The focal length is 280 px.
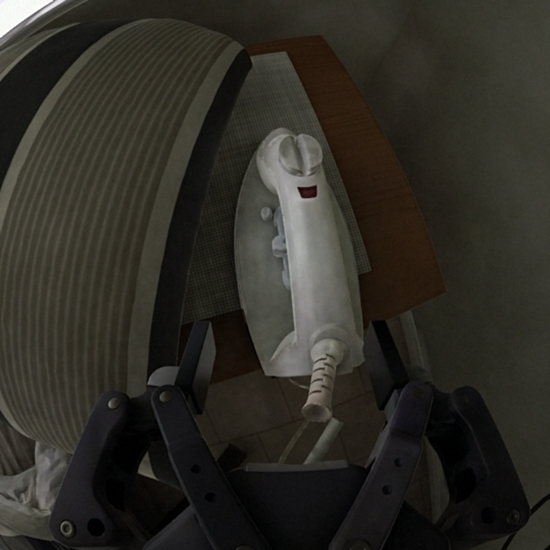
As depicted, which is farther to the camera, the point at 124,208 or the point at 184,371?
the point at 124,208

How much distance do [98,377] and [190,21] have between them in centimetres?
47.7

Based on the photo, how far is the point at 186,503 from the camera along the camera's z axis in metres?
0.719

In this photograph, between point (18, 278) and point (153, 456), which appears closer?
point (18, 278)

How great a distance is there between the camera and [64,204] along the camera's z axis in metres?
0.117

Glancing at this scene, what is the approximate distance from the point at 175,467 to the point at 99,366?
0.324 feet

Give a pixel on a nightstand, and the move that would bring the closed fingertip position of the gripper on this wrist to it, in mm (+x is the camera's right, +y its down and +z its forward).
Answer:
(361, 172), offset (94, -144, 165)

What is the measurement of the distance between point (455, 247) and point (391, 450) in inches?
24.80

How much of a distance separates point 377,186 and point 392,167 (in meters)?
0.037

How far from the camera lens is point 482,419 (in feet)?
0.221

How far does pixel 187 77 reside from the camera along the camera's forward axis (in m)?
0.164

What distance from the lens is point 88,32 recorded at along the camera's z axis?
0.421ft

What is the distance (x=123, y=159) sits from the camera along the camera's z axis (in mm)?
137

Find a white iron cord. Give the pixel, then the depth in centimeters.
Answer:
[318,452], 10.6 centimeters

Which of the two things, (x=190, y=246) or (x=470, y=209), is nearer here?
(x=190, y=246)

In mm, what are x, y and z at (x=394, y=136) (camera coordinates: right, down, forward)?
(315, -364, 622)

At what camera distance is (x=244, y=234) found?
0.248m

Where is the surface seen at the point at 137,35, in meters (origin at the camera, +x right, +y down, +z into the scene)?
(-0.110, -0.191, 0.143)

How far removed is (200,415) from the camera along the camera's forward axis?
86.6 cm
